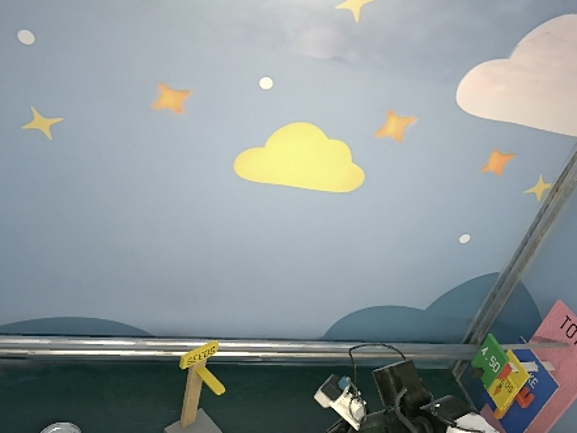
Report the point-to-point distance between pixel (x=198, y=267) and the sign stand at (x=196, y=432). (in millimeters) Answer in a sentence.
Measured point to point, pixel (x=198, y=267) and the sign stand at (x=196, y=432) are 336 millimetres apart.
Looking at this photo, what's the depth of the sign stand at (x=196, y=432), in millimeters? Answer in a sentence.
The distance from the camera to the sign stand at (x=196, y=432) is 1038 millimetres.
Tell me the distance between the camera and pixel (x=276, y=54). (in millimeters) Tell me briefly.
In camera coordinates, pixel (x=276, y=54) has a depth of 874 millimetres.
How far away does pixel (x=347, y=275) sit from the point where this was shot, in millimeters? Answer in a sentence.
The distance from the camera to pixel (x=347, y=275) comes out to 1179 millimetres.
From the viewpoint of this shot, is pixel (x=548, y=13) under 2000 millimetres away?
Yes.
